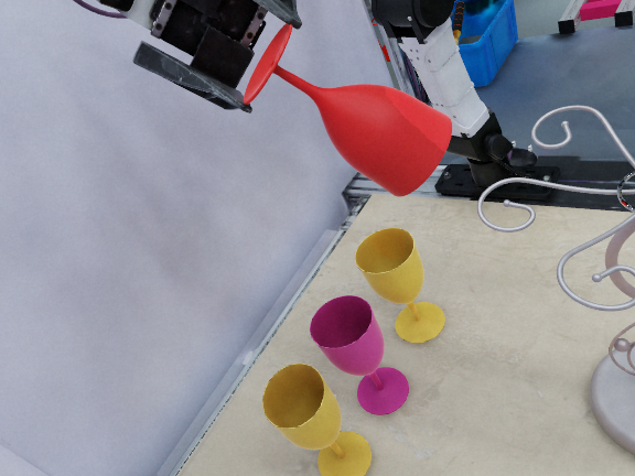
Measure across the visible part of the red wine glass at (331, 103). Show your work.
Real size ≈ 18.1 cm
Edge pixels: (258, 61), (437, 165)
Size in pixels = √((437 − 258)² + (165 − 61)²) = 207 px
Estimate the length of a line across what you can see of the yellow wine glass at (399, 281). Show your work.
Real size ≈ 18.3 cm
Edge pixels: (375, 232), (429, 340)
Size in pixels = √((429 − 375)² + (340 − 232)²) = 121 px
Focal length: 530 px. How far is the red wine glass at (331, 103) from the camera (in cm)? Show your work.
Depth = focal length × real size / size in pixels = 530 × 18.1 / 207 = 46.3 cm
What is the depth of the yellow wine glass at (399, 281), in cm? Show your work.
Depth = focal length × real size / size in pixels = 530 × 18.3 / 121 = 80.2 cm
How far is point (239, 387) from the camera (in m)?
0.893
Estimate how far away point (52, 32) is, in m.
0.665
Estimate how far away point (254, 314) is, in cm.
99.5
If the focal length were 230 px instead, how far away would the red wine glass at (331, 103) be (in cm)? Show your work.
Depth = focal length × real size / size in pixels = 230 × 18.1 / 207 = 20.1 cm
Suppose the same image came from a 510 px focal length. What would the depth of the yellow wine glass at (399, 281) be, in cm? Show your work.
Depth = focal length × real size / size in pixels = 510 × 18.3 / 121 = 77.1 cm
